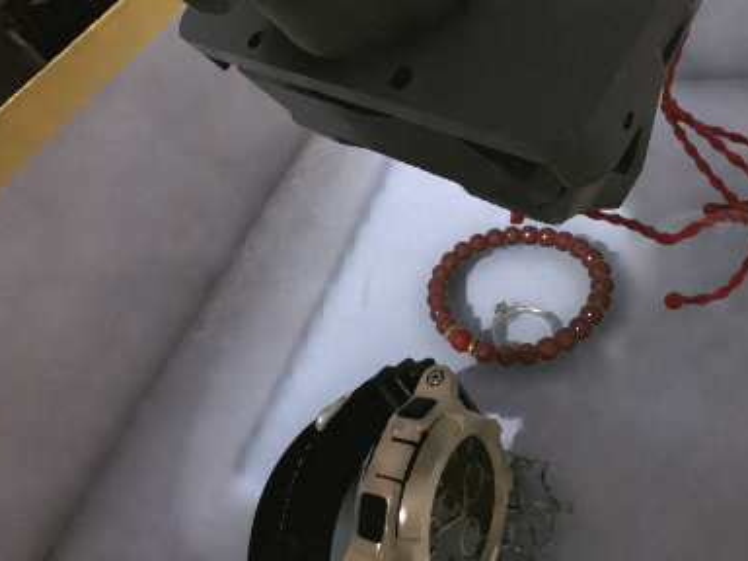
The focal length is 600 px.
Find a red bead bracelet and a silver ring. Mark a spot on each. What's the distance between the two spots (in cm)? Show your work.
Red bead bracelet: pixel (448, 324), depth ≈ 20.0 cm
Silver ring: pixel (505, 308), depth ≈ 20.5 cm
Gap across the image ≈ 2.1 cm
Depth gap = 20.5 - 20.0 = 0.5 cm
Distance = √(gap across the image² + depth gap²) = √(2.1² + 0.5²) = 2.2 cm
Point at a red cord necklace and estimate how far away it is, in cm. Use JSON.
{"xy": [711, 209], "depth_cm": 17.1}
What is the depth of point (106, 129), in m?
0.205
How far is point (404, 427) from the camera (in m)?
0.130
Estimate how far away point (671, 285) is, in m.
0.198
